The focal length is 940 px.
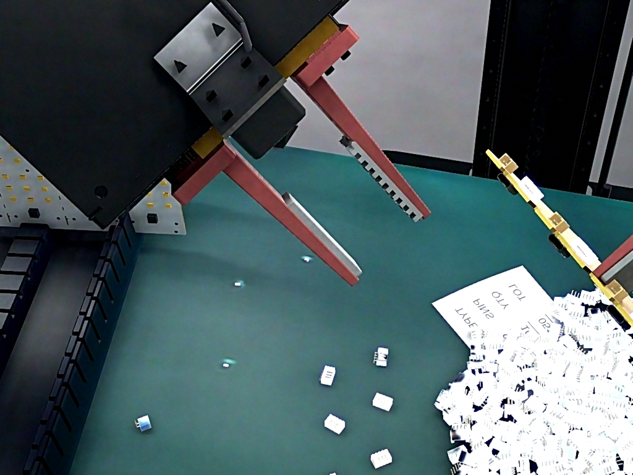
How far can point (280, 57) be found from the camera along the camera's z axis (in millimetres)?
327

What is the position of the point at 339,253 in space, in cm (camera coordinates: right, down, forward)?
(0.9, 0.6, 36.2)

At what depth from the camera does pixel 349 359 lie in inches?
22.64

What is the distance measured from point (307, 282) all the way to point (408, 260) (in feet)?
0.231

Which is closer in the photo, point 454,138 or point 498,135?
point 498,135

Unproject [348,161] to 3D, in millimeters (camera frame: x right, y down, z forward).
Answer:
(24, -57, 705)

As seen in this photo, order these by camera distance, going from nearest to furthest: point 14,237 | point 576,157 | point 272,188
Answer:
point 272,188, point 14,237, point 576,157

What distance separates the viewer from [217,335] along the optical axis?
591 mm

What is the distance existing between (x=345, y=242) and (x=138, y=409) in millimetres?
183

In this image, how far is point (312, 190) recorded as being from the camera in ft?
2.245

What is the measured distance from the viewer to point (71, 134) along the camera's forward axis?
32.3cm

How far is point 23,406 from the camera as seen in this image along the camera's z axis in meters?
0.554

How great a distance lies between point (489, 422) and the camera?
20.67 inches

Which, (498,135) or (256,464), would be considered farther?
(498,135)

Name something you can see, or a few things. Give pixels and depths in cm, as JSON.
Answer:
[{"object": "tiny connector", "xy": [516, 410], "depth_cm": 52.3}]

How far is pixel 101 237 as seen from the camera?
2.140 feet

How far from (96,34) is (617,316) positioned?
0.214 metres

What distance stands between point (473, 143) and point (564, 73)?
2.731 ft
